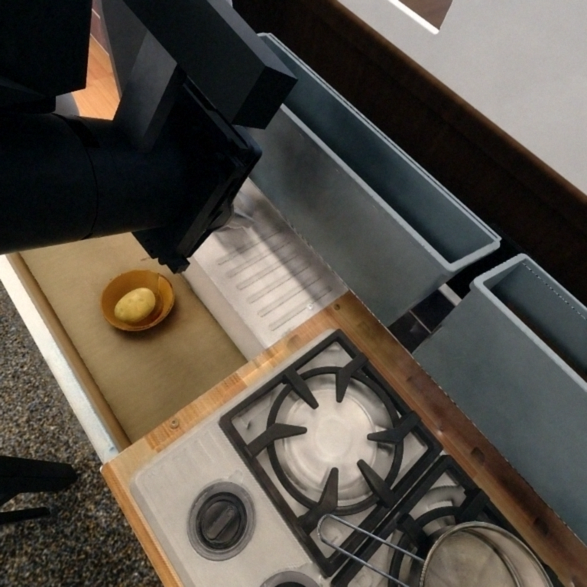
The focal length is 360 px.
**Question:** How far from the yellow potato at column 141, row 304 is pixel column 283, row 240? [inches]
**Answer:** 6.9 inches

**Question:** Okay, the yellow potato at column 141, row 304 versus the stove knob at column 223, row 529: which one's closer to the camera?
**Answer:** The stove knob

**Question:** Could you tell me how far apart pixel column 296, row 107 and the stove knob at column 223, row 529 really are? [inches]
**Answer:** 12.8 inches

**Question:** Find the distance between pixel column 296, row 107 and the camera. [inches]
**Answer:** 11.9 inches

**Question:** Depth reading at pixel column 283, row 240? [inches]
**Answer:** 15.8 inches

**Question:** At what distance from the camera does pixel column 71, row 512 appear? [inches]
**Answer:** 26.9 inches

